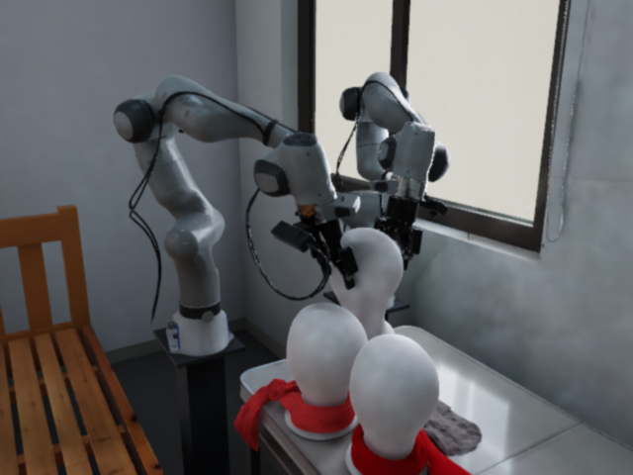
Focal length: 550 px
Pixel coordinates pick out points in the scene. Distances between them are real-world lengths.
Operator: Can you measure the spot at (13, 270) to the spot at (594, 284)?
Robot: 7.9 feet
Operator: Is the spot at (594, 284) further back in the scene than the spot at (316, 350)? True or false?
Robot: true
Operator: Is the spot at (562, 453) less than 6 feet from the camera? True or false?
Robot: true
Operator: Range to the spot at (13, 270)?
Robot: 8.4 feet
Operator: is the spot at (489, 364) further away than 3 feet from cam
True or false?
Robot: true
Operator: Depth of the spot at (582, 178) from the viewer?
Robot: 4.6 feet
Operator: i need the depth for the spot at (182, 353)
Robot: 5.0 feet
